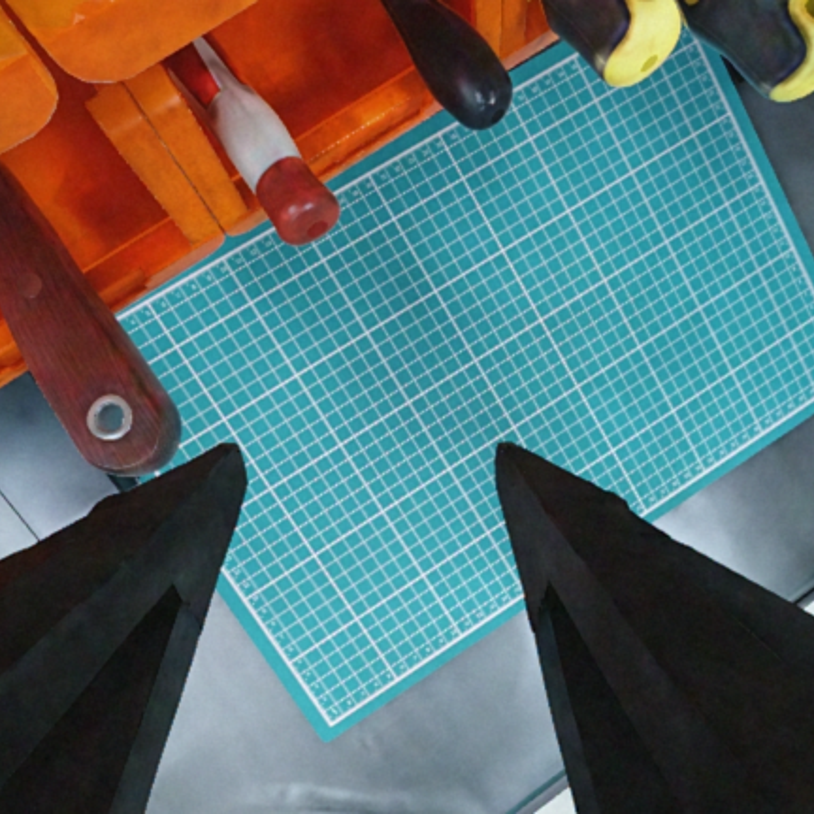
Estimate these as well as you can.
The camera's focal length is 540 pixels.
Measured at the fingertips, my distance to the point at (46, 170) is 16.8 cm.
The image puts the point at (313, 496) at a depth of 33.1 cm.
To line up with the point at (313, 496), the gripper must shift left.
